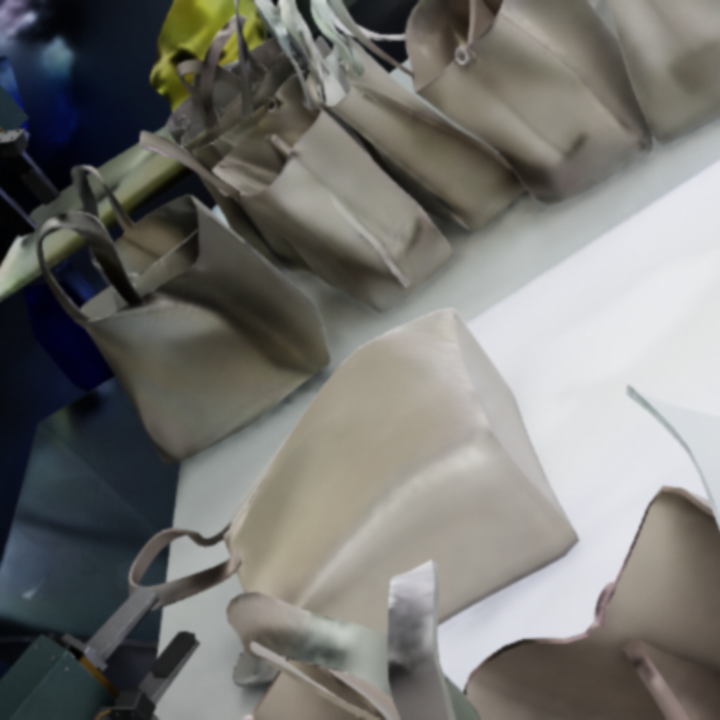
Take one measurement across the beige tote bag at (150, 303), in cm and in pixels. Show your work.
Actual span ≈ 22.5 cm
Opposite edges: (94, 340), (246, 241)
Apparent span = √((246 − 94)² + (340 − 241)²) = 181 px
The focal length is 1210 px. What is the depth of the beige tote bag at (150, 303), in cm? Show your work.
Depth = focal length × actual span ÷ apparent span = 1210 × 22.5 ÷ 181 = 150.4 cm
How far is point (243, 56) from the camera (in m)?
1.660
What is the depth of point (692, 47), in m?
1.272
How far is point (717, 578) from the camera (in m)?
0.548
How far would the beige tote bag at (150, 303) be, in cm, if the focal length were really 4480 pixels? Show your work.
Depth = focal length × actual span ÷ apparent span = 4480 × 22.5 ÷ 181 = 556.9 cm
